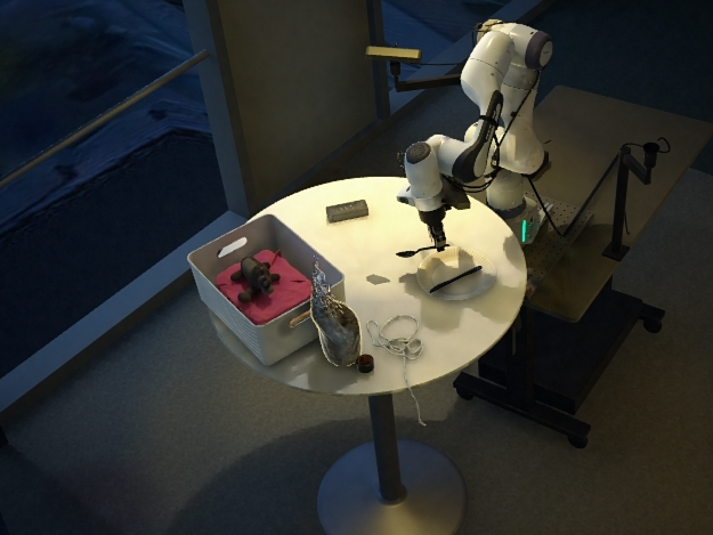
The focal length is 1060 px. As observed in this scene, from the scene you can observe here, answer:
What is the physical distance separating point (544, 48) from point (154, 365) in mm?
2254

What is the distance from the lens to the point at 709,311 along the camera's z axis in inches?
169.81

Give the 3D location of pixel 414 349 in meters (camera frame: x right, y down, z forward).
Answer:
(0.154, 0.218, 2.804)

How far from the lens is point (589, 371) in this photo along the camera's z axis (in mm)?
3870

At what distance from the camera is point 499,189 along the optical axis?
3181 mm

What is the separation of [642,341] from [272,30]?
2044mm

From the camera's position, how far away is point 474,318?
286.9cm

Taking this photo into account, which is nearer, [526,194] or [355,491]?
[526,194]

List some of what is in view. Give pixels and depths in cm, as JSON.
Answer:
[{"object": "brown plush toy", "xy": [260, 269], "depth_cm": 285.7}, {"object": "dark grey block", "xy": [343, 213], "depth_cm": 321.2}, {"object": "white paper plate", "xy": [430, 274], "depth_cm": 301.0}, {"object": "clear bag", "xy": [340, 321], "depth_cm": 270.2}]

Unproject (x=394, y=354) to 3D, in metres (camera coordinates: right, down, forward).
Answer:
(0.099, 0.228, 2.782)

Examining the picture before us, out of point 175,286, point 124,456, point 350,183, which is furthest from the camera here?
point 175,286

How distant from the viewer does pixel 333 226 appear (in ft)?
10.551

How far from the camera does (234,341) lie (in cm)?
289.0

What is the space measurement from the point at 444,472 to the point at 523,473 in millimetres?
282

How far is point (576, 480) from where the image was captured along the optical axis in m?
3.757

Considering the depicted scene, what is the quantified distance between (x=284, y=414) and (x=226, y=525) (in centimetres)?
53.0

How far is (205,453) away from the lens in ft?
13.144

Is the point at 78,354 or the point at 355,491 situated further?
the point at 78,354
